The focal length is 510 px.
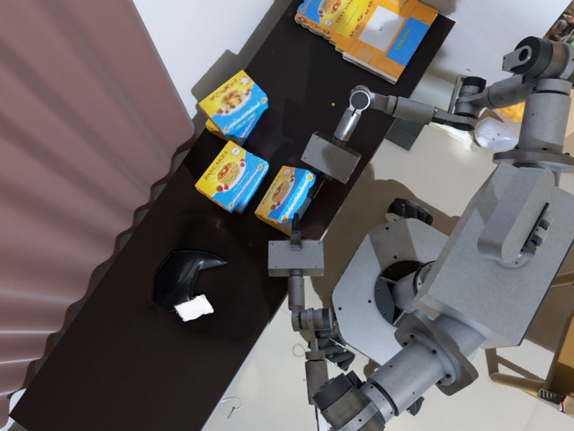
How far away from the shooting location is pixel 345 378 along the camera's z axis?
35.80 inches

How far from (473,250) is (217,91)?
2.895ft

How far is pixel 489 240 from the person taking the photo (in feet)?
2.487

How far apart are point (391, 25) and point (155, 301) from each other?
1.142 metres

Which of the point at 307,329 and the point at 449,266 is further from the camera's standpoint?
the point at 307,329

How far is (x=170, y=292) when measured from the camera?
4.798 ft

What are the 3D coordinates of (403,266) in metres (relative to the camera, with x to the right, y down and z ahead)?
(0.420, 0.184, 1.852)

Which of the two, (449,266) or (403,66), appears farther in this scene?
(403,66)

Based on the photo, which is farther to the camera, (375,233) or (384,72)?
(375,233)

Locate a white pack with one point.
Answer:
[195,308]

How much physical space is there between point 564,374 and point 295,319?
96.2 centimetres

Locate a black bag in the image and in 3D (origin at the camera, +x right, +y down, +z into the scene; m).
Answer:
(177, 267), at (-0.320, 0.154, 1.478)

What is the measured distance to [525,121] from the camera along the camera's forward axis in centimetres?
104.1

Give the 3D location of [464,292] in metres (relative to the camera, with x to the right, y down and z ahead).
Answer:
(0.309, 0.134, 0.903)

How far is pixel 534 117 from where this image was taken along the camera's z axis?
1.024 meters

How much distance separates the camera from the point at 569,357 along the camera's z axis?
1.629 metres

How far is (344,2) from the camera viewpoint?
1680mm

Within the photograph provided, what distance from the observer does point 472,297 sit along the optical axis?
0.900 m

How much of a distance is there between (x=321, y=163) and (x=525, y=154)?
0.552 m
